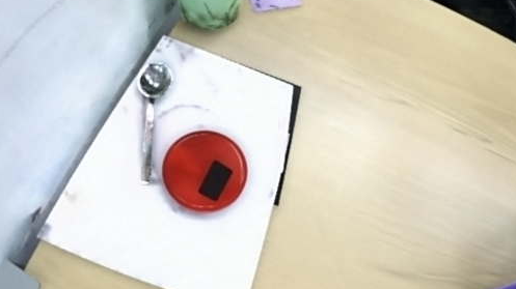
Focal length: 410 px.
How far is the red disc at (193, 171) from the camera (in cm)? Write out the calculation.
Actual span: about 9.1 cm
Opposite edges: (161, 171), (248, 171)
Apparent span = 248 - 161 = 87 px
Distance = focal length * actual span / apparent span = 410 * 9.1 / 87 = 42.9 cm
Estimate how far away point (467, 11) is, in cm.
147.7
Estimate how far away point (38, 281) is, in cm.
37.7
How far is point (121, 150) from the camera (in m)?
0.45
